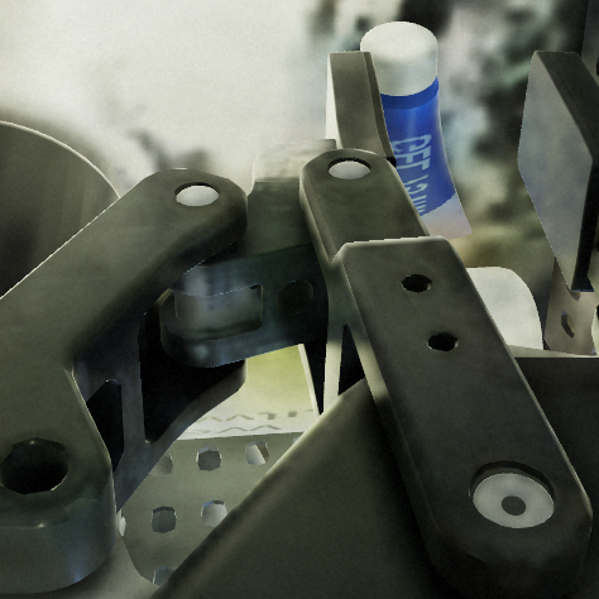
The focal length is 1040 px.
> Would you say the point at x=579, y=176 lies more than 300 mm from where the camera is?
No.
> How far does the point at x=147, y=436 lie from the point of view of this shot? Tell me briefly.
That's 119 mm.
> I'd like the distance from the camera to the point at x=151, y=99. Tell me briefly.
Its depth is about 188 mm.
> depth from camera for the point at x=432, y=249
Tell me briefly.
Around 103 mm.
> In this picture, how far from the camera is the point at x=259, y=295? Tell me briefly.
Approximately 126 mm.
